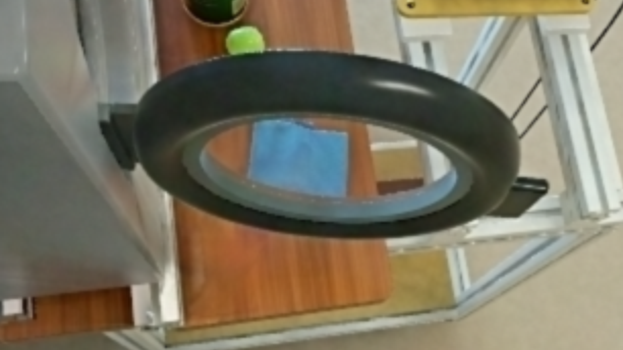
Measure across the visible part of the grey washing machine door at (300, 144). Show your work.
Actual size: about 23.0 cm
Endpoints: (128, 144), (521, 144)
Size in the image = 521 - 128 = 393 px
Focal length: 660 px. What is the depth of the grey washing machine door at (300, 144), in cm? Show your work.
Distance = focal length * actual size / size in the image = 660 * 23.0 / 393 = 38.6 cm
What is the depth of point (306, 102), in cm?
32.6
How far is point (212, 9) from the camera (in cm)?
66.4
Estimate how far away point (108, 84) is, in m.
0.565
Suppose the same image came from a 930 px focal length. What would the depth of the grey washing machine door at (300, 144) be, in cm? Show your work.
Distance = focal length * actual size / size in the image = 930 * 23.0 / 393 = 54.4 cm
